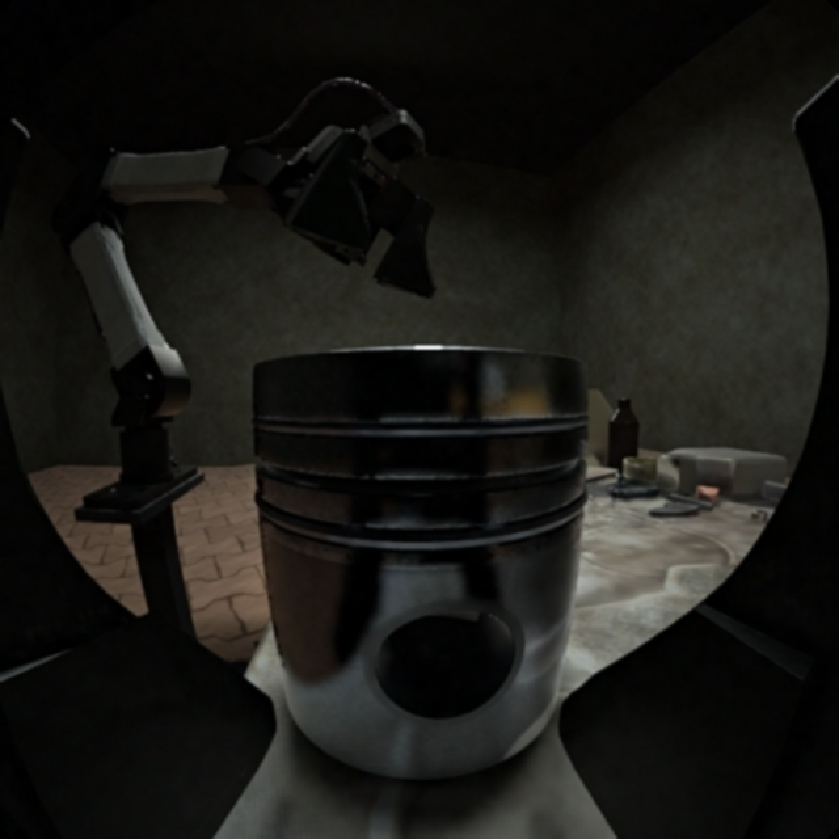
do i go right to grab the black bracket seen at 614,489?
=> Yes.
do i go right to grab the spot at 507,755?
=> Yes.
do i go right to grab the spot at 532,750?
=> Yes.
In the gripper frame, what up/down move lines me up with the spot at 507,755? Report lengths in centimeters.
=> Down: 3.5 centimeters.
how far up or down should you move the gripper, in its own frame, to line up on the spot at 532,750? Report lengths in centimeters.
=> Down: 3.7 centimeters.
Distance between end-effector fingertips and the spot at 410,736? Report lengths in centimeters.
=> 1.9 centimeters.
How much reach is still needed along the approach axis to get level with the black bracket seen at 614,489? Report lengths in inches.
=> 12.2 inches.
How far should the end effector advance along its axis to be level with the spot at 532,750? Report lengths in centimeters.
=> 2.1 centimeters.
